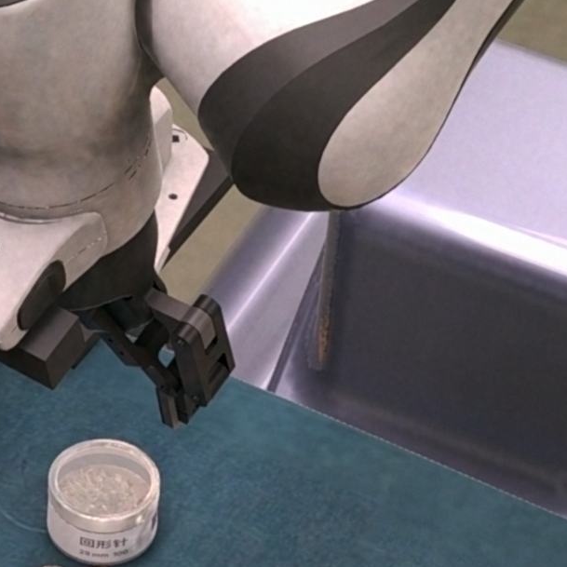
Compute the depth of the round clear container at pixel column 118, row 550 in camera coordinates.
Relative to the camera, the round clear container at pixel column 118, row 550 sits at a depth of 1483 mm.
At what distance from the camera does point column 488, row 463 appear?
Point column 488, row 463 lies at roughly 1770 mm from the camera.
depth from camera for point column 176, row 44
In camera coordinates, point column 176, row 44 has a depth of 1098 mm.
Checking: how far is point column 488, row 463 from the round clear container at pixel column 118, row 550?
Point column 488, row 463 and the round clear container at pixel column 118, row 550 sit about 362 mm from each other.
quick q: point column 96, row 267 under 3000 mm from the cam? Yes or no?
Yes.
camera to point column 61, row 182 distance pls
The z-distance from the camera to point column 61, row 182 is 1137 mm.
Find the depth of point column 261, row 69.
Along the camera's viewing axis, point column 261, row 69 is 1062 mm out.
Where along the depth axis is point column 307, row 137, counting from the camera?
Point column 307, row 137 has a depth from the camera of 1062 mm.
